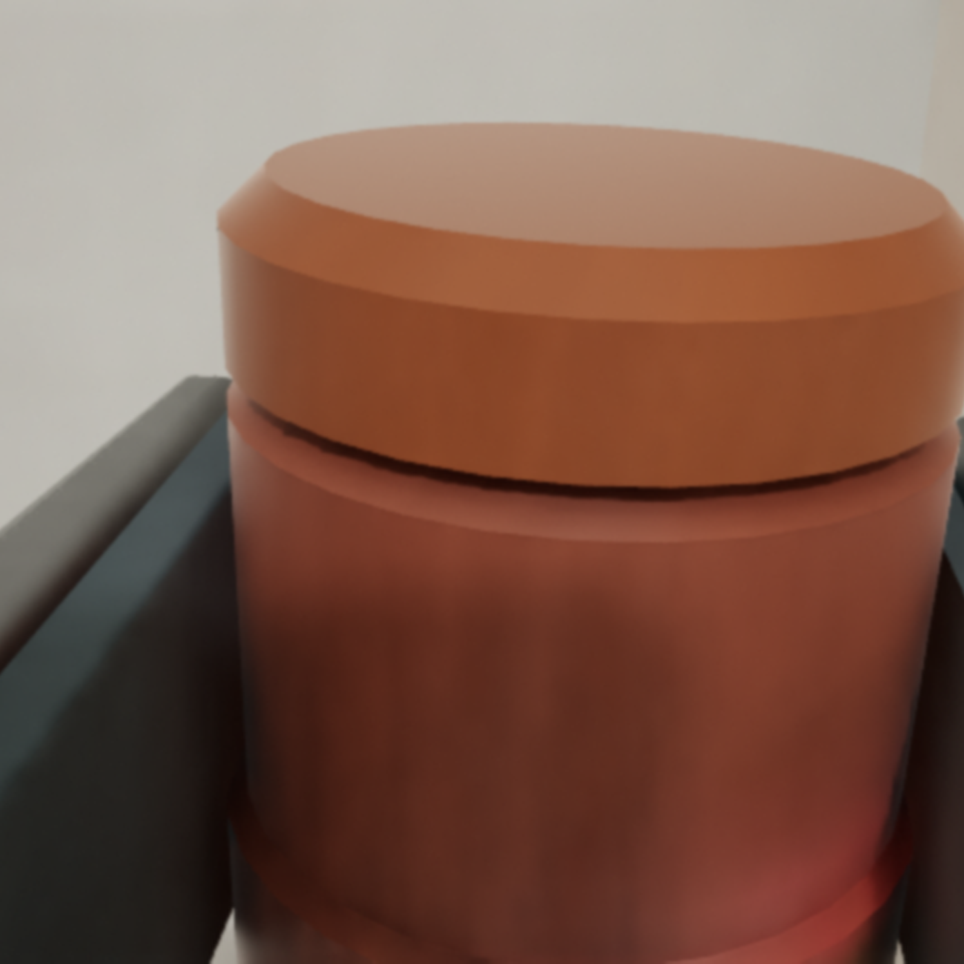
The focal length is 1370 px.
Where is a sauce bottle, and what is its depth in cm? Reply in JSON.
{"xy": [507, 646], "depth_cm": 5.0}
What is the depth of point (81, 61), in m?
0.232
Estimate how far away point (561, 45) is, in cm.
26.3
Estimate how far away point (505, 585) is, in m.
0.049
